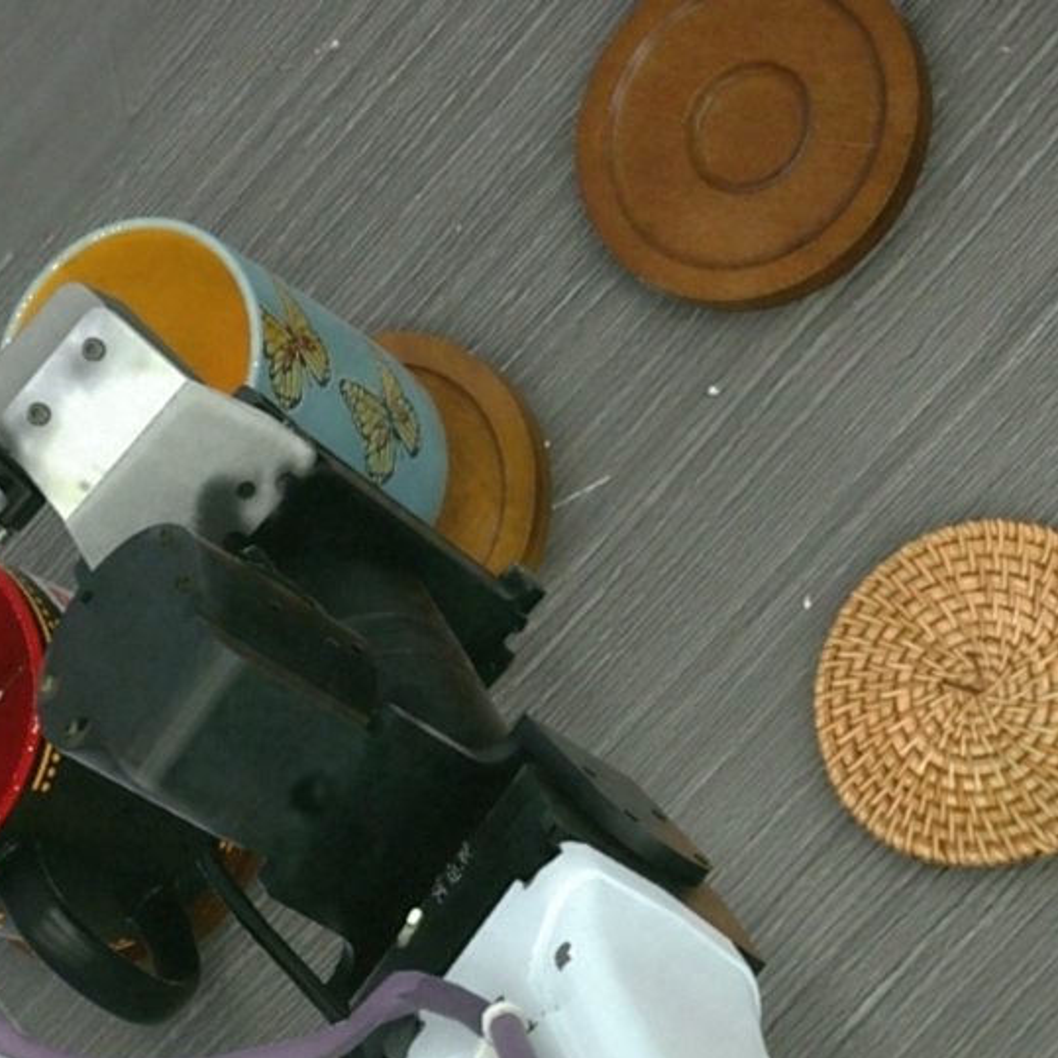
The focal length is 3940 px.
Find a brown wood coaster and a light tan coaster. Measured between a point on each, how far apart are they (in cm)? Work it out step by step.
Brown wood coaster: pixel (752, 126), depth ≈ 115.5 cm
Light tan coaster: pixel (1041, 713), depth ≈ 106.9 cm
Gap across the image ≈ 18.5 cm
Depth gap = 115.5 − 106.9 = 8.6 cm
Straight-line distance = √(gap across the image² + depth gap²) = √(18.5² + 8.6²) = 20.4 cm
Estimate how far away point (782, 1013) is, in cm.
109.4
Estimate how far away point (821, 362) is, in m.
1.134
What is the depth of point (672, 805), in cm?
112.5
